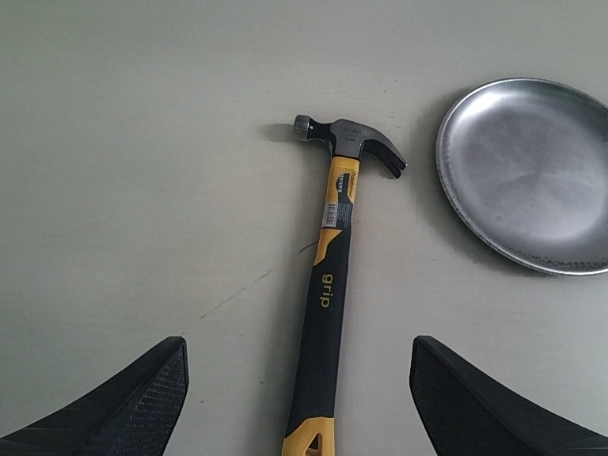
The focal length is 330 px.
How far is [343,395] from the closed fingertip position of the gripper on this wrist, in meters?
0.16

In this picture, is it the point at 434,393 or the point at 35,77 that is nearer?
the point at 434,393

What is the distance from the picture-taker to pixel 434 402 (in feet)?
0.34

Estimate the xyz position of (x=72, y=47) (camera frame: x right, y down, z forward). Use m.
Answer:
(-0.247, -0.192, 0.356)

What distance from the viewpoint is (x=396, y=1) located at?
392 millimetres

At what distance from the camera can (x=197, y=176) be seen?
31.0 cm

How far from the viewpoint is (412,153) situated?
0.32 meters

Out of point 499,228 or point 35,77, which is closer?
point 499,228

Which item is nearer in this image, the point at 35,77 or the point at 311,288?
the point at 311,288

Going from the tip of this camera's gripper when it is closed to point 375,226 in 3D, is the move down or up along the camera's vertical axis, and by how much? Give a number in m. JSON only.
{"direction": "up", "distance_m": 0.048}

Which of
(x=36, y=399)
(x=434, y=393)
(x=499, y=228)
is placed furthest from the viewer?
(x=499, y=228)

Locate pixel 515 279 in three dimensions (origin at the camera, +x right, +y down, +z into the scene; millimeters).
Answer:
(181, 44, 286)

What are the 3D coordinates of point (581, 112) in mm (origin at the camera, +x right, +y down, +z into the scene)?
(279, -117, 336)

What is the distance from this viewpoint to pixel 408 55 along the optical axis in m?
0.36

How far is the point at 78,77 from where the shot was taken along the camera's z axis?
0.34 meters

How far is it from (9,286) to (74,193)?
0.296 feet

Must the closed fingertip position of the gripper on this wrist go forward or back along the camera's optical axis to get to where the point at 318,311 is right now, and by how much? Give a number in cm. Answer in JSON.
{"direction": "forward", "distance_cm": 13.2}

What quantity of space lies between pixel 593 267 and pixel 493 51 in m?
0.25

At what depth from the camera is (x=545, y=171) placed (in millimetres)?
321

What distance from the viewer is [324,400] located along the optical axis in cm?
23.2

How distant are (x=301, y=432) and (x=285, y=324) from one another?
75mm

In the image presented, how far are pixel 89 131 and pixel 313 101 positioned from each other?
221mm

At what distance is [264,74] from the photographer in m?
0.35

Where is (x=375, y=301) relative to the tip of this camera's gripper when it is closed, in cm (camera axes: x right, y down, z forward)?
(6.0, 1.4, 15.7)

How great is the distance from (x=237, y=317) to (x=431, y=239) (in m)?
0.18

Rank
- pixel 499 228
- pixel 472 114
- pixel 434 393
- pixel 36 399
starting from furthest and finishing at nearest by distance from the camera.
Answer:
pixel 472 114, pixel 499 228, pixel 36 399, pixel 434 393

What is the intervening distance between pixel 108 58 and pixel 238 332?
31.6 centimetres
